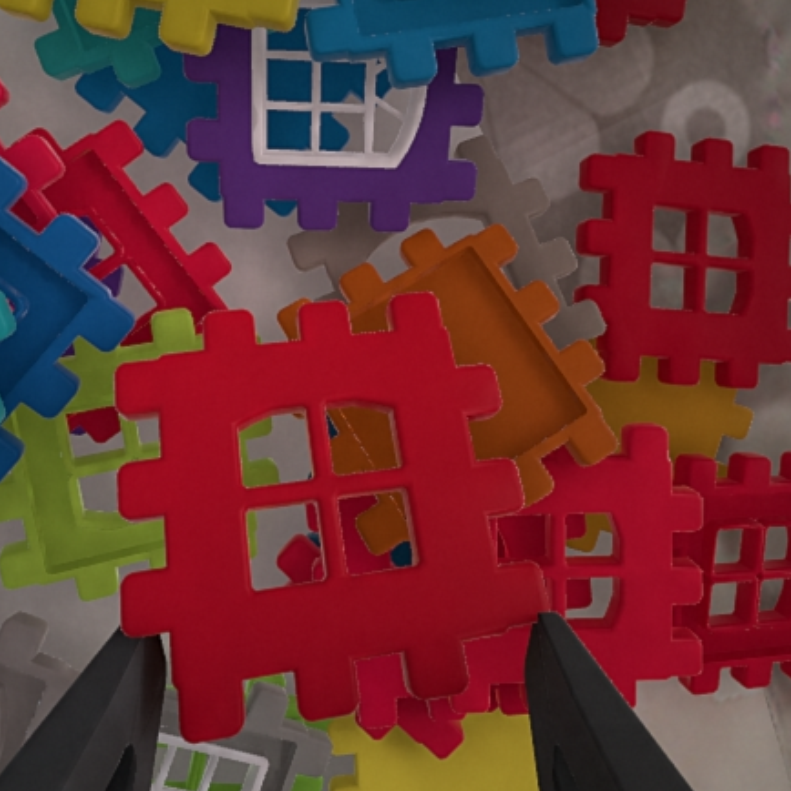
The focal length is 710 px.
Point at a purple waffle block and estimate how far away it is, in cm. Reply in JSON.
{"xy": [421, 148], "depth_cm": 13.6}
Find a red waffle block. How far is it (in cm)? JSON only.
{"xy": [203, 385], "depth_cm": 10.2}
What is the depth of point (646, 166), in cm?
15.6
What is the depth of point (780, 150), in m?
0.162
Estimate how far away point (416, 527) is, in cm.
9.7
